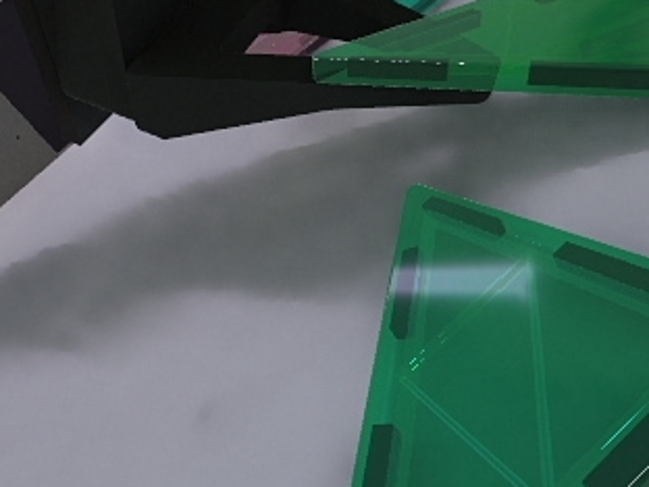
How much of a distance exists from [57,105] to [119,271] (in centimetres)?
7.9

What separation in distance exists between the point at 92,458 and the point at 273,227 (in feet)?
0.244

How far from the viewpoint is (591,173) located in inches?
4.09

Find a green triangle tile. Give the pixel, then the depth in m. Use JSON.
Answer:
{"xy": [531, 38], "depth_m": 0.106}

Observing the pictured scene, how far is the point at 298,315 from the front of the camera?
0.118 meters

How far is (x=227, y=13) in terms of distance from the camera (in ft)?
0.412

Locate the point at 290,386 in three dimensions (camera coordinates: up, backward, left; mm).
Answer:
(-27, -103, 8)

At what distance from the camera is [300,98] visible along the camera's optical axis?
116 millimetres

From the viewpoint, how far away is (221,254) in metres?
0.161

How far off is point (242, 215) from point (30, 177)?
1.734ft

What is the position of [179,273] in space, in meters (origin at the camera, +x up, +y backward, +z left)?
(-0.009, -0.167, 0.047)

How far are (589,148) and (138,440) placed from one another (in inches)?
4.33

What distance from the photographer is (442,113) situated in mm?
154

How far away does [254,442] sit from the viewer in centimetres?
9.7

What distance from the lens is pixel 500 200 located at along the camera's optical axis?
11.2 cm
